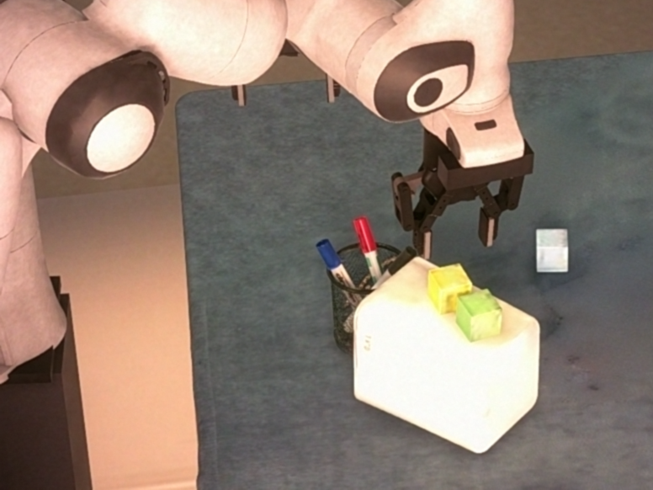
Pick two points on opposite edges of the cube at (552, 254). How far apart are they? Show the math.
Actual span: about 4.8 cm
Endpoints: (552, 229), (552, 271)
Span in pixels = 271 - 229 = 42 px
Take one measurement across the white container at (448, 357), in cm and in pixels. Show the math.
Actual span: about 21.6 cm
Endpoints: (356, 311), (535, 401)
Span in pixels = sqrt((535 - 356)^2 + (401 - 311)^2) = 200 px
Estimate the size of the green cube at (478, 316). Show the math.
Actual span: about 4.8 cm
Endpoints: (472, 293), (485, 338)
Span in pixels = sqrt((485 - 472)^2 + (338 - 293)^2) = 47 px
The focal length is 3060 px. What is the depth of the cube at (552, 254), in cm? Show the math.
Depth = focal length * actual span / span in pixels = 3060 * 4.8 / 42 = 349.7 cm
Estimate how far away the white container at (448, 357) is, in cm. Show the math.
Depth = focal length * actual span / span in pixels = 3060 * 21.6 / 200 = 330.5 cm
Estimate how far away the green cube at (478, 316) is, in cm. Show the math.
Depth = focal length * actual span / span in pixels = 3060 * 4.8 / 47 = 312.5 cm
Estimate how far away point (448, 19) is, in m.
2.876
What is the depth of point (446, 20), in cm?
287.5
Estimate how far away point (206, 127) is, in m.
3.661
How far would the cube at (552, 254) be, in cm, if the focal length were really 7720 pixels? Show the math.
Depth = focal length * actual span / span in pixels = 7720 * 4.8 / 42 = 882.3 cm
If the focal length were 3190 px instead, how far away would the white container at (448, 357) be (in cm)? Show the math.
Depth = focal length * actual span / span in pixels = 3190 * 21.6 / 200 = 344.5 cm
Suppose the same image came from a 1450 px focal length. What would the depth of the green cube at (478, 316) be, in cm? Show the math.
Depth = focal length * actual span / span in pixels = 1450 * 4.8 / 47 = 148.1 cm
